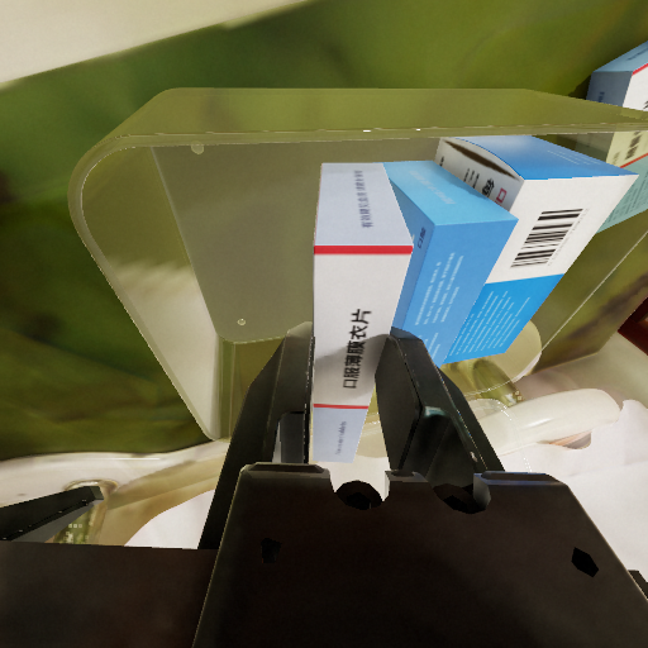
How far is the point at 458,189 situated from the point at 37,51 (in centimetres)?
18.3

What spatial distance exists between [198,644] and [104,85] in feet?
0.590

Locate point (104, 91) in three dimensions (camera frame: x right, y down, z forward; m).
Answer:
(-0.094, -0.099, 0.122)

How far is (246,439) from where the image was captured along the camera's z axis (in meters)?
0.059

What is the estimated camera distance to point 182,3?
111mm

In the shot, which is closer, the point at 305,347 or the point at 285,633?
the point at 285,633

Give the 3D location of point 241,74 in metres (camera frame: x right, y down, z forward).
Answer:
(-0.037, -0.112, 0.128)

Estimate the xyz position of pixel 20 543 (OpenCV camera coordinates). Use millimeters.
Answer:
(-32, 23, 31)

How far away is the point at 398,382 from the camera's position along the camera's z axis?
2.86 inches

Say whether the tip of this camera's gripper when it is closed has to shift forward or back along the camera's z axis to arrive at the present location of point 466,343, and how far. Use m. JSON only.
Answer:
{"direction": "forward", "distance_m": 0.082}

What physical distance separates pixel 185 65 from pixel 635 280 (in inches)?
18.17

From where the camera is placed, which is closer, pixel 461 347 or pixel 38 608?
pixel 38 608

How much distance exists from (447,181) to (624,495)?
34.4 cm

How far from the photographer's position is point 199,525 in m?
0.281

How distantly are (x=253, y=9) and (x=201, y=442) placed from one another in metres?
0.386

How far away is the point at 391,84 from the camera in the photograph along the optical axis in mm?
143

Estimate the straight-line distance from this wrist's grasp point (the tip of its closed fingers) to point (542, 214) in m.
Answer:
0.105

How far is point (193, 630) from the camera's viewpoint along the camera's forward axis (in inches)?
1.02

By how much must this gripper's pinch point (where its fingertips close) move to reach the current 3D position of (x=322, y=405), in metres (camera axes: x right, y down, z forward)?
(-0.010, 0.032, 0.005)

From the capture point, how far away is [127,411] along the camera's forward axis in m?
0.280

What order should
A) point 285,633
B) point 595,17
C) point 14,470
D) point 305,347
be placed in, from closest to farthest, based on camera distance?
point 285,633 → point 305,347 → point 595,17 → point 14,470

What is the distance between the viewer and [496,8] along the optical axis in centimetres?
13.2

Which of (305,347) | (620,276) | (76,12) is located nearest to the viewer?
(305,347)

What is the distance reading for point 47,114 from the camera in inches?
4.84

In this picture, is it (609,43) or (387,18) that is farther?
(609,43)

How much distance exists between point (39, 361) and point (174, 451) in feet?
0.640

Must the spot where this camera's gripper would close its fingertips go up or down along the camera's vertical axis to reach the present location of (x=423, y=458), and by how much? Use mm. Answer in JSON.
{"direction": "down", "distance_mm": 30}
